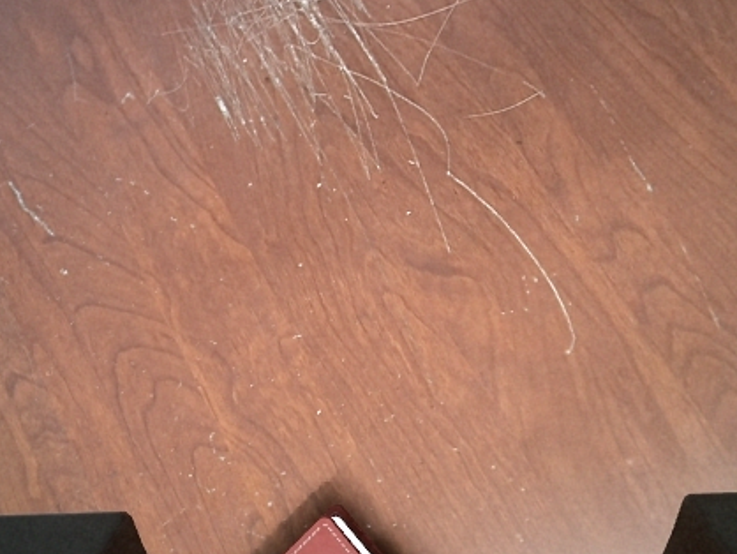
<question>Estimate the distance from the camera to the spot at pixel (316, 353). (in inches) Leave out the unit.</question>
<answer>12.3</answer>
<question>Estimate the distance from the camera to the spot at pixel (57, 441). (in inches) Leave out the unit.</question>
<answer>13.6</answer>
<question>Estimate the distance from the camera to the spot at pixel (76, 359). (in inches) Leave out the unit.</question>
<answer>13.7</answer>
